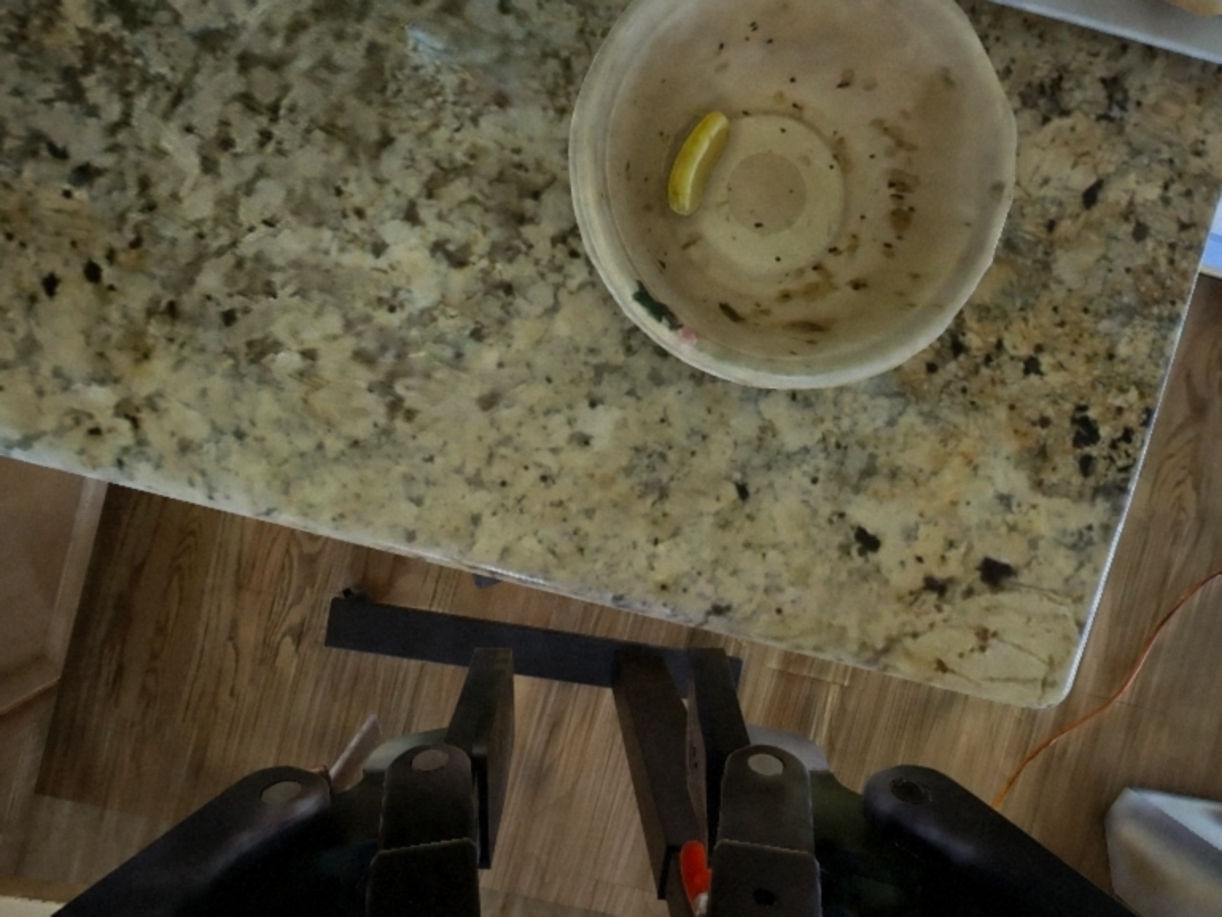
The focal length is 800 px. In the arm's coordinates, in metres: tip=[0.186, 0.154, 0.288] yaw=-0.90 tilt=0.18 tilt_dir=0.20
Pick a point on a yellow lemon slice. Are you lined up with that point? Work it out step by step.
Yellow lemon slice: pixel (689, 185)
Where the gripper would land: (566, 511)
Offset right in the picture ≈ 0.062 m
Offset up in the picture ≈ 0.168 m
Picture right, in the arm's axes = (cos(yaw), sin(yaw)) = (cos(-0.90), sin(-0.90)) = (0.622, -0.783)
Picture up, in the arm's axes = (-sin(yaw), cos(yaw)) = (0.783, 0.622)
Move = offset right × picture right + offset up × picture up = 0.062 × (0.622, -0.783) + 0.168 × (0.783, 0.622) = (0.170, 0.056) m
New position = tip + move = (0.186, 0.154) + (0.170, 0.056) = (0.356, 0.210) m
Distance to move = √(0.170² + 0.056²) = 0.179 m
Lined up (within 0.02 m)? 0.179 ≥ 0.02, so no
